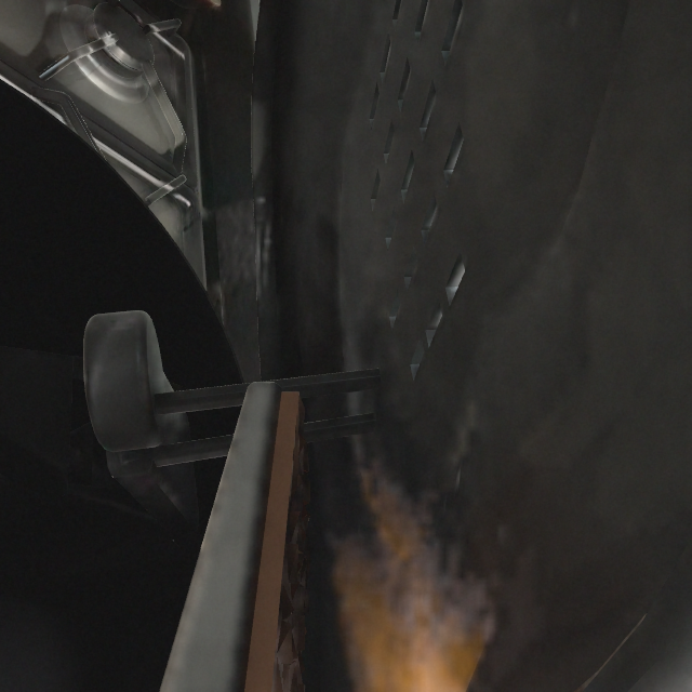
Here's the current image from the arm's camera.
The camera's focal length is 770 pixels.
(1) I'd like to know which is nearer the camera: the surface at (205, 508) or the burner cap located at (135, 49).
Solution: The surface at (205, 508) is closer.
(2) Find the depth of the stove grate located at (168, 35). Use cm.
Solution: 87.8 centimetres or so.
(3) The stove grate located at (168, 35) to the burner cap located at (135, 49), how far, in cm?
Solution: Straight line: 12.1 centimetres.
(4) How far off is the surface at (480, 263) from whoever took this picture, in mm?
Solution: It's 89 millimetres away.
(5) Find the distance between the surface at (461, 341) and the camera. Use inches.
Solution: Maybe 3.8 inches.
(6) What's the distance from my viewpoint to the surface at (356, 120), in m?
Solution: About 0.162 metres from the camera.
